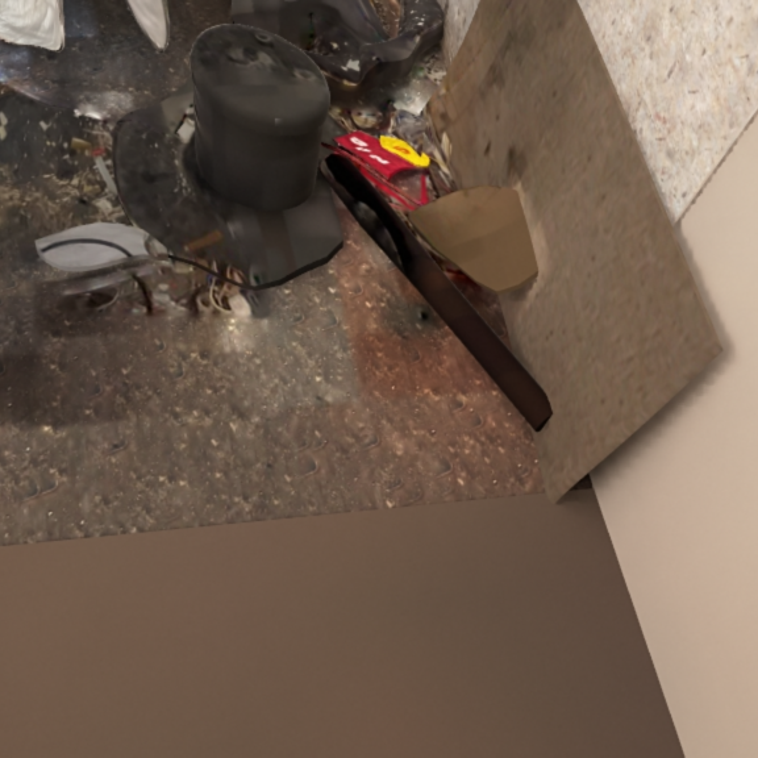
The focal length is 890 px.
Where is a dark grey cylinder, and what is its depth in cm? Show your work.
Pixel: (257, 165)
Edge pixels: (167, 250), (326, 83)
Size in pixels = sqrt((326 - 167)^2 + (250 - 83)^2) = 231 px
Real size ≈ 20.1 cm
Depth = focal length * real size / size in pixels = 890 * 20.1 / 231 = 77.4 cm
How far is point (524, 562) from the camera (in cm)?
69.0
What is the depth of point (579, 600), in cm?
67.8
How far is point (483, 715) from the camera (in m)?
0.63
